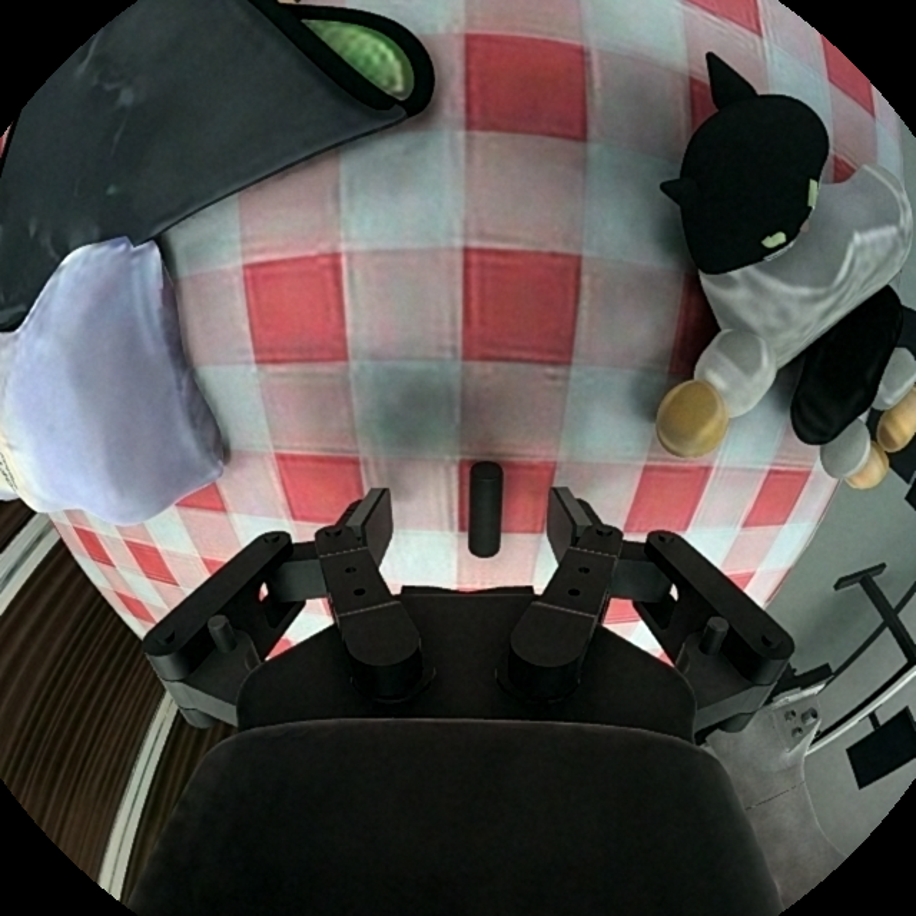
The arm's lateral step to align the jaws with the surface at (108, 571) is 12 inches to the left.
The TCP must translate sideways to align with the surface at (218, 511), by 5 inches to the left.
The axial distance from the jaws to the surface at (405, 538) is 1 inch.
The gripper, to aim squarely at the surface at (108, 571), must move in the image down.
